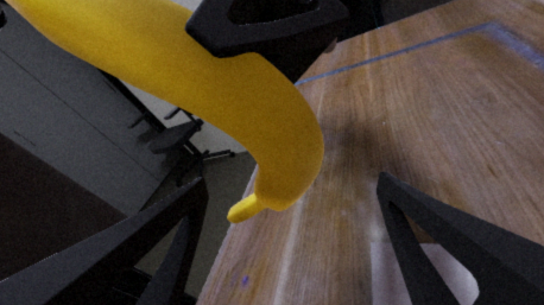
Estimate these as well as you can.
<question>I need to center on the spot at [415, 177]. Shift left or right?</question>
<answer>right</answer>
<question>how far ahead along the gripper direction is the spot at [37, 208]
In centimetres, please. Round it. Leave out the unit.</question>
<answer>13</answer>
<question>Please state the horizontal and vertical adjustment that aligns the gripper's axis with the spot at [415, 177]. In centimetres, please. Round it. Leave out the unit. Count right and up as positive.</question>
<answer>[15, -10]</answer>
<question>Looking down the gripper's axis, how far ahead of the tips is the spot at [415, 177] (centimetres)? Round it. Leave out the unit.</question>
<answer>12</answer>
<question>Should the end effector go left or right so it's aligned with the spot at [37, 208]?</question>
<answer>left</answer>
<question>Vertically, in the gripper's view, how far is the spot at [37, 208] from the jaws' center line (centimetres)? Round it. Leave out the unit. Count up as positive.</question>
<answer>-15</answer>
